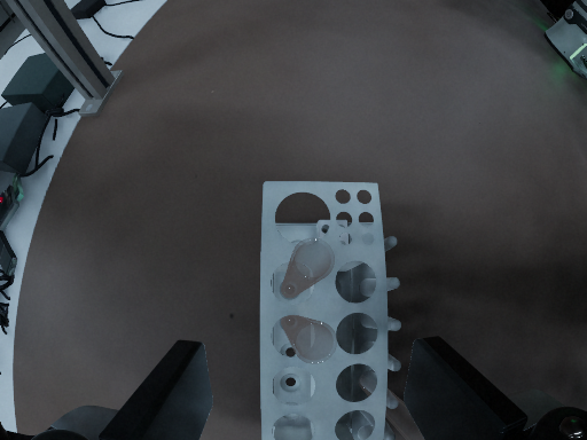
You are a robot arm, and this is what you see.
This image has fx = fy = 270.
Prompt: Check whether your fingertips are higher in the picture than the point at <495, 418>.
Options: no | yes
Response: yes

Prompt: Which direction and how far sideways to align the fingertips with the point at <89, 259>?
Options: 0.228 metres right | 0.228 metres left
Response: 0.228 metres left

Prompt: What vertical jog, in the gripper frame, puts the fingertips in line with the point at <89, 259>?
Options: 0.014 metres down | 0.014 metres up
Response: 0.014 metres down

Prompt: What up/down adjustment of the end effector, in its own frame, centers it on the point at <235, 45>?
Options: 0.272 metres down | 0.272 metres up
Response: 0.272 metres up

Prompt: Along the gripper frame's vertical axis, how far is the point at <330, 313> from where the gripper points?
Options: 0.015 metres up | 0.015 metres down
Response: 0.015 metres down

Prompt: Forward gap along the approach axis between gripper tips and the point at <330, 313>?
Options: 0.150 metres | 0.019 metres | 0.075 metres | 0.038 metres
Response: 0.075 metres

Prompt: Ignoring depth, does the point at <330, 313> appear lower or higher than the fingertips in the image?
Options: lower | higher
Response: higher

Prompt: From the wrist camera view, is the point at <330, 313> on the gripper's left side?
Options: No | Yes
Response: No

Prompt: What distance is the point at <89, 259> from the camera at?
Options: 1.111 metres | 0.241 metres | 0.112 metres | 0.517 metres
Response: 0.241 metres

